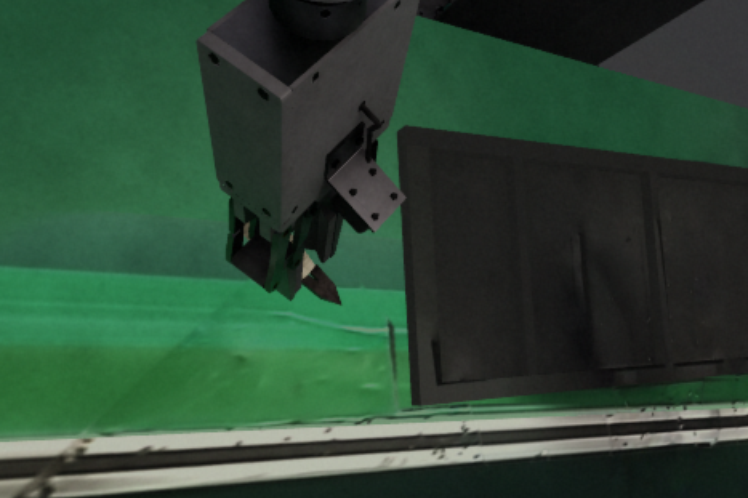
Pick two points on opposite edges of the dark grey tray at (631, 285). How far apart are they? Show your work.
Physical span ~ 22.0 cm
Edges: (587, 147), (600, 387)
Span in the image = sqrt((600 - 587)**2 + (387 - 147)**2) = 240 px
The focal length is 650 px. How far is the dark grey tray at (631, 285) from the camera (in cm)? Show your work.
Distance = focal length * physical span / span in the image = 650 * 22.0 / 240 = 59.6 cm
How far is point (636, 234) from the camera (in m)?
0.63
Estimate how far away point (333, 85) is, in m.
0.25
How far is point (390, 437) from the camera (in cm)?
49.0
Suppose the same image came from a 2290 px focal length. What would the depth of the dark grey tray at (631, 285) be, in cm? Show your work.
Distance = focal length * physical span / span in the image = 2290 * 22.0 / 240 = 209.9 cm
